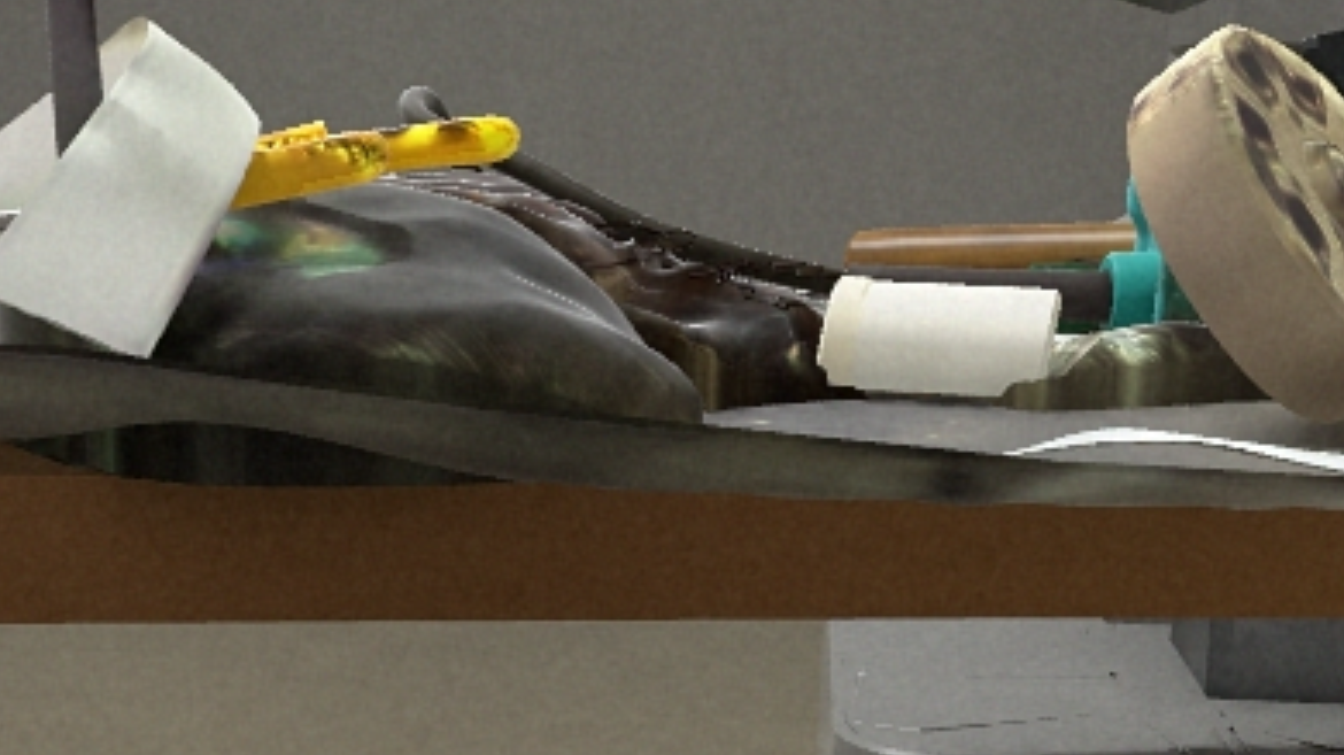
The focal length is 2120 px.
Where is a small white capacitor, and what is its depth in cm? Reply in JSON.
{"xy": [1008, 339], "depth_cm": 52.8}
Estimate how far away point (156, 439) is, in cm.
40.6
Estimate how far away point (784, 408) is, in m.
0.522
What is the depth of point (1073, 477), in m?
0.397
